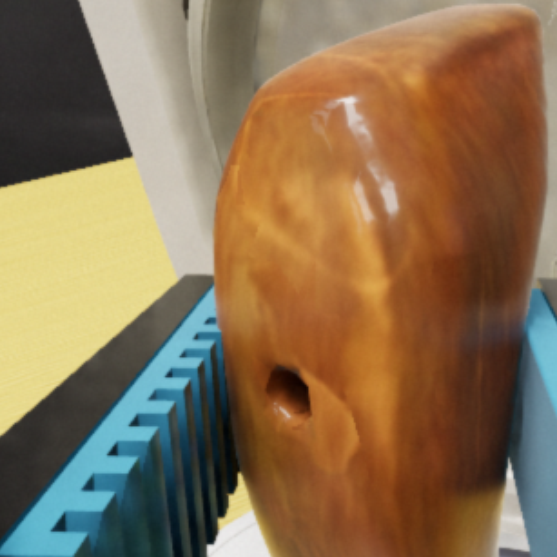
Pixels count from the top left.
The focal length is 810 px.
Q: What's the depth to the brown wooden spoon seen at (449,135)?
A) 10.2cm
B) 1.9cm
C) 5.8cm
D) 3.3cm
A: C)
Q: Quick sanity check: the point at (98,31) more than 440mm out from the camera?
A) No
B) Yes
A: A)
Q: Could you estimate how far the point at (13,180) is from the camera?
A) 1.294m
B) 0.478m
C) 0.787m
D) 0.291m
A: A)
